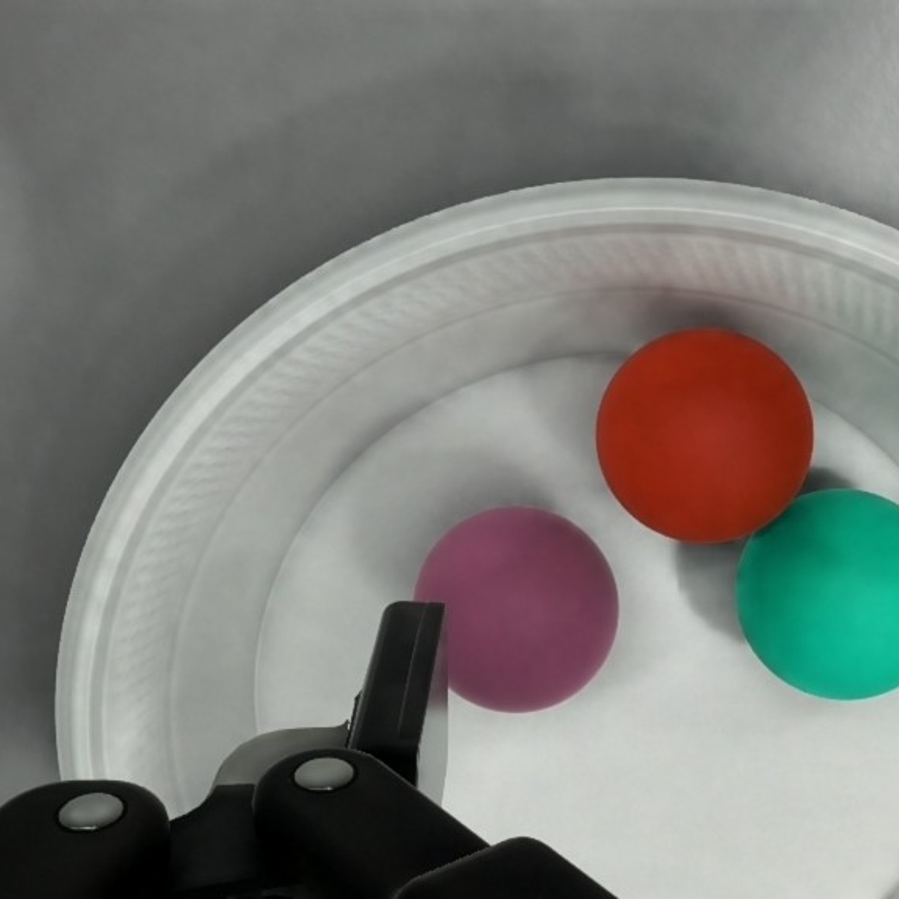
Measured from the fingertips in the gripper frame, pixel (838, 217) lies 2.0 cm right, 4.2 cm up and 8.1 cm forward.
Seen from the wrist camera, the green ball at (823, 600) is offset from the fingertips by 1.9 cm right.
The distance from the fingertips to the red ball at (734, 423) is 6.6 cm.
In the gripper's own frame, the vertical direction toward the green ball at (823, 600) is down.
